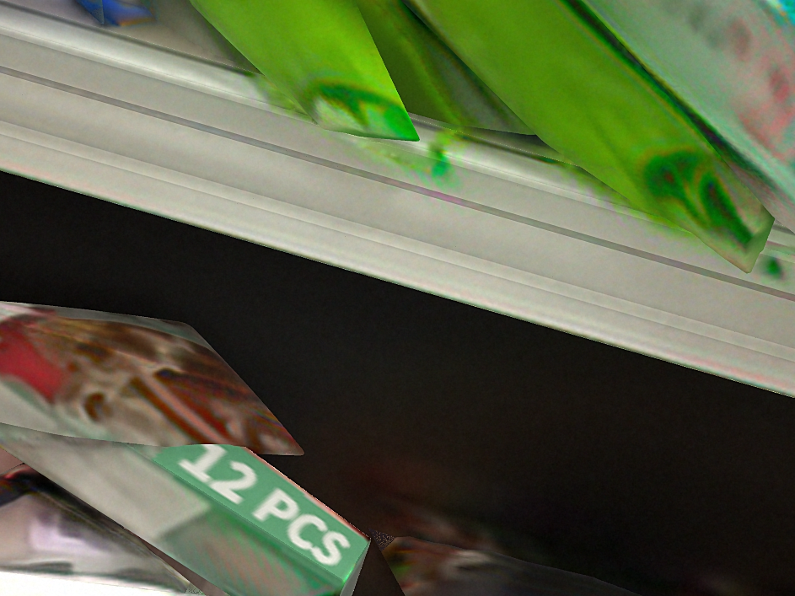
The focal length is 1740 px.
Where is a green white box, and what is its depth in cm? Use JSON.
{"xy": [206, 487], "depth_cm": 75.4}
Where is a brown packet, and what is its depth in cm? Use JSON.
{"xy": [33, 366], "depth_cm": 75.5}
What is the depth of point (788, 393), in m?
0.661
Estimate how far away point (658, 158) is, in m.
0.609
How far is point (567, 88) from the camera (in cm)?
60.4
